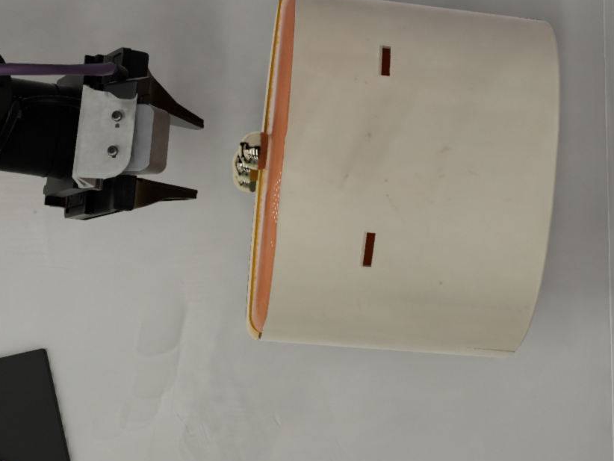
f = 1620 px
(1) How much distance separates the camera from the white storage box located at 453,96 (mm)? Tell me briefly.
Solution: Somewhere near 973 millimetres.
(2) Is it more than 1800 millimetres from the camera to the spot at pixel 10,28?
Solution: no
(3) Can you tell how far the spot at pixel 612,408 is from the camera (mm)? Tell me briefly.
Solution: 1214 millimetres, roughly.
